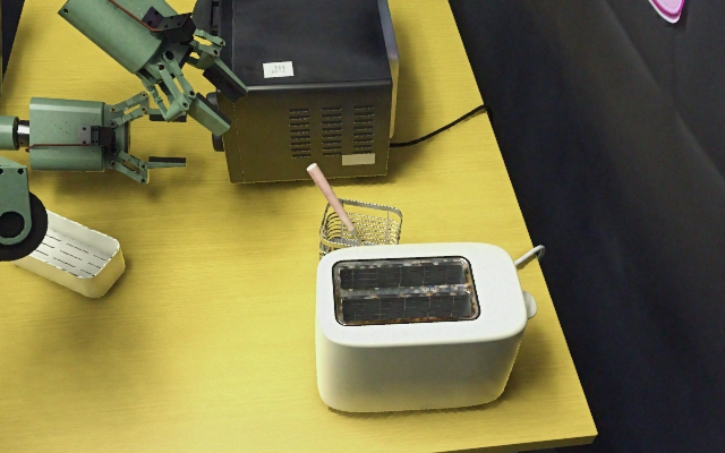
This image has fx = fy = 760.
Q1. Work out which of the silver wire utensil holder at (372,244) and the white toaster at (448,350) is closer to the camera.
1. the silver wire utensil holder
2. the white toaster
A1. 2

Q2. what depth is point (356,164) at
1. 1917 millimetres
2. 1089 millimetres
A2. 2

Q3. depth of the pink handled utensil at (344,219)
1. 969 millimetres
2. 1404 millimetres
A3. 1

